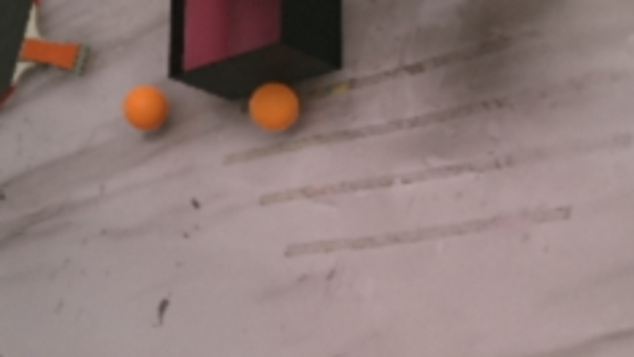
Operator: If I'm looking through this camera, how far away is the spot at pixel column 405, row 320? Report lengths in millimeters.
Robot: 994 mm
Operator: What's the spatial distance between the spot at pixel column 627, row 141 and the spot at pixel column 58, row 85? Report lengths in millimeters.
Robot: 632 mm
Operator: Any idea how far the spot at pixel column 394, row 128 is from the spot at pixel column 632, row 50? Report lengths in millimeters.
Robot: 203 mm
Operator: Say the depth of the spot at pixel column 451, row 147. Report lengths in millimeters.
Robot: 1005 mm
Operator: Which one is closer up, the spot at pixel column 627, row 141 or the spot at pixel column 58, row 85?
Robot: the spot at pixel column 627, row 141
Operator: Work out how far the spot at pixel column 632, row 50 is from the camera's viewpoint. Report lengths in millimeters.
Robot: 926 mm
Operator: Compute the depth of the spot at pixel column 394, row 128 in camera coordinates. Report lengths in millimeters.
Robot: 1044 mm
